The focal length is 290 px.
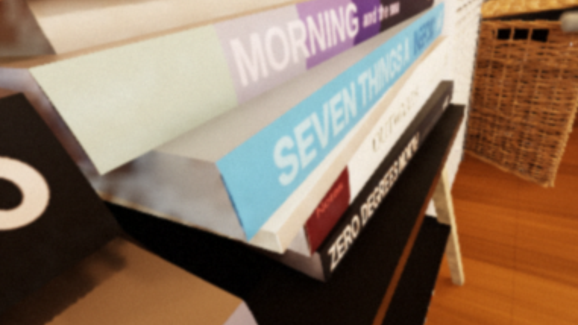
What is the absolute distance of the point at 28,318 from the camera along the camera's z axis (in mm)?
68

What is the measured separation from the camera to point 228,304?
59 millimetres

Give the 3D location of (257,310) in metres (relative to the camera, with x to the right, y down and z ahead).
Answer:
(-0.012, 0.057, 0.110)

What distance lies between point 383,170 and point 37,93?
12.3cm

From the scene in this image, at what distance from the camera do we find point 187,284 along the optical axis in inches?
2.60

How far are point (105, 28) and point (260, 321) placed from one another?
98mm

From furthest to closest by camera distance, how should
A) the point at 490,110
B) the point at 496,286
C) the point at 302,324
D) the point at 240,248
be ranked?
1. the point at 490,110
2. the point at 496,286
3. the point at 240,248
4. the point at 302,324

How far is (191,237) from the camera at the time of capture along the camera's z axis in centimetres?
15.5

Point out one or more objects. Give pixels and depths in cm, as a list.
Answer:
- book (293,219): 6.9 cm

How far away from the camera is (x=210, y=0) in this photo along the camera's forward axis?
0.086 meters

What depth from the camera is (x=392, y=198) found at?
148 millimetres

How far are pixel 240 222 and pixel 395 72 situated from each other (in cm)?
10.4

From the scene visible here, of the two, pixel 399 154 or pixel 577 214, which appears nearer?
pixel 399 154

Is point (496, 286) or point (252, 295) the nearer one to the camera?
point (252, 295)

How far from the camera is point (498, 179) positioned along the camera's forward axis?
0.943 meters

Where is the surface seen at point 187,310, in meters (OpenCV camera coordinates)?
(-0.020, 0.030, 0.060)

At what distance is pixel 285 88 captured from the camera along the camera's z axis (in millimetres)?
84

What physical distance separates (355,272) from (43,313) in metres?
0.093
